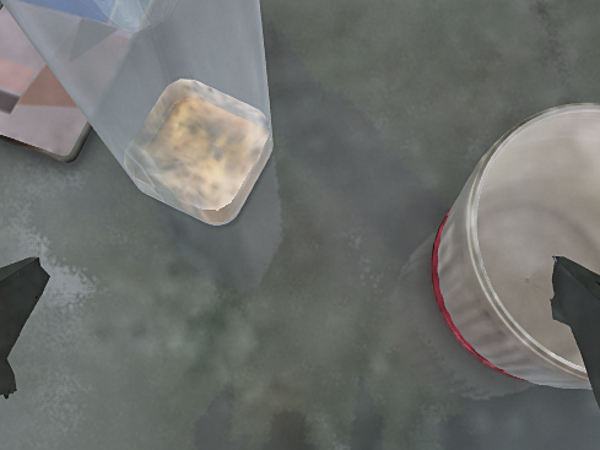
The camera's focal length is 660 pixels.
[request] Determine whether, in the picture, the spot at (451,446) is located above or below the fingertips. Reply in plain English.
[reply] The spot at (451,446) appears below the fingertips in the picture.
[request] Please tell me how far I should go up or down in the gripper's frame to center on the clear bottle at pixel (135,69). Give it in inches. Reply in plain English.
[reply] In the wrist camera image, the vertical offset of the clear bottle at pixel (135,69) from the gripper's pointing line is 1.1 in up.
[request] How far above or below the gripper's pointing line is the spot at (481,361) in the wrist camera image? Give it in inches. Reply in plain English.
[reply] In the wrist view, the vertical jog that puts the tool tip in line with the spot at (481,361) is 4.3 in down.
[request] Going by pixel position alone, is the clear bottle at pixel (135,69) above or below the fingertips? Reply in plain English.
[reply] In the photo, the clear bottle at pixel (135,69) is above the fingertips.
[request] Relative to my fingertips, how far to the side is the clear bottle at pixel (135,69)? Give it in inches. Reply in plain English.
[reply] Measured left/right from the fingertips, the clear bottle at pixel (135,69) sits 1.6 in left.
